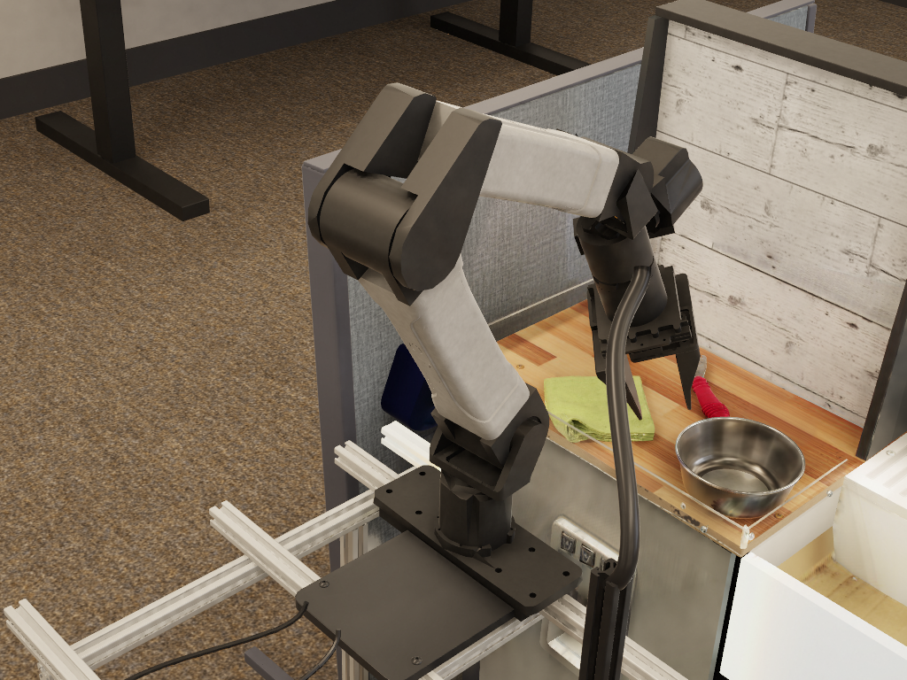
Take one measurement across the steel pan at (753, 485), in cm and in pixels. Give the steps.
Real size ≈ 11.6 cm
Opposite edges: (681, 431), (788, 495)
Size in the image = √((788 - 681)² + (495 - 431)²) = 125 px
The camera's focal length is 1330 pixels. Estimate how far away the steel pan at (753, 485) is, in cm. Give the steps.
Distance = focal length × real size / size in the image = 1330 × 11.6 / 125 = 123.4 cm
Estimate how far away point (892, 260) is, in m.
1.255
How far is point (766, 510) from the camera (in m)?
1.203
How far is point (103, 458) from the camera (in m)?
2.135
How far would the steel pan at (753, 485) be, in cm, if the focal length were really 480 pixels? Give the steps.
Distance = focal length × real size / size in the image = 480 × 11.6 / 125 = 44.5 cm
